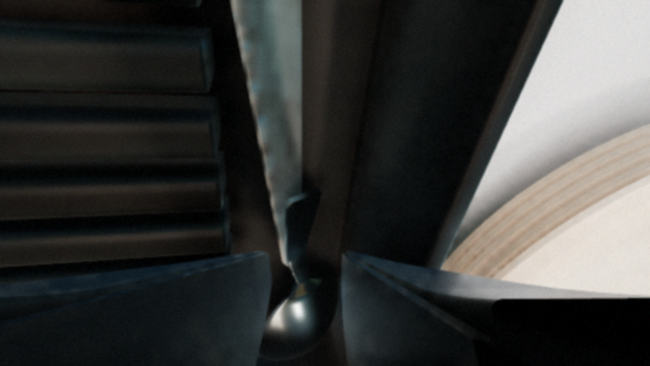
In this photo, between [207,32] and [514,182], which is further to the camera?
[514,182]

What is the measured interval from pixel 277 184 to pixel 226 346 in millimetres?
39

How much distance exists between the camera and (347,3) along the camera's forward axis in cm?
6.7

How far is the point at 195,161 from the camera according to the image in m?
0.077

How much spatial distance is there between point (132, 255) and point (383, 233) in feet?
0.200

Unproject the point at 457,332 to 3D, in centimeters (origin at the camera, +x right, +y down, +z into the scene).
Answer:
(0.7, 0.8, 1.7)

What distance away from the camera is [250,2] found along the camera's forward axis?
0.055m

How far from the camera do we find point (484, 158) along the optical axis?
0.047 m

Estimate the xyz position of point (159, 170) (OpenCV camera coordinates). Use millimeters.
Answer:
(-37, -3, 72)

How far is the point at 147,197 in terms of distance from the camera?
2.77 inches

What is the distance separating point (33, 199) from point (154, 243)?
0.025 m

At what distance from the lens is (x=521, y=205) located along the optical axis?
114 mm

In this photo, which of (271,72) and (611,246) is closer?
(271,72)

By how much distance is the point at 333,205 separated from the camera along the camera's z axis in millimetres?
99

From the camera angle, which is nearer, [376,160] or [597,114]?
[376,160]

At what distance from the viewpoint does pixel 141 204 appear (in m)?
0.071

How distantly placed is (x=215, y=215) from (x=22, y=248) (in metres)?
0.041
